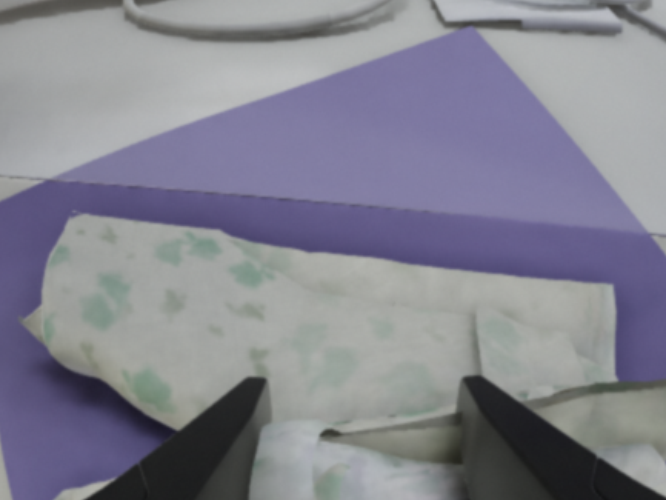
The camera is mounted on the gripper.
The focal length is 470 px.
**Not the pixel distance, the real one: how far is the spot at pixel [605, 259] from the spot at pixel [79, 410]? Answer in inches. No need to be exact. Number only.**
8

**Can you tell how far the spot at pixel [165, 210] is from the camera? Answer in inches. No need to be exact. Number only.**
7

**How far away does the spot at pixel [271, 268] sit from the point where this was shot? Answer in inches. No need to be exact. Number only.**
6

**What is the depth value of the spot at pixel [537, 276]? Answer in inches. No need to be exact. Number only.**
6

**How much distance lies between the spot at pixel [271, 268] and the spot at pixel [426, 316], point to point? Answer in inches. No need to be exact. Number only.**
2

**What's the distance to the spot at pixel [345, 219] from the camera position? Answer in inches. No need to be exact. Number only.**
7

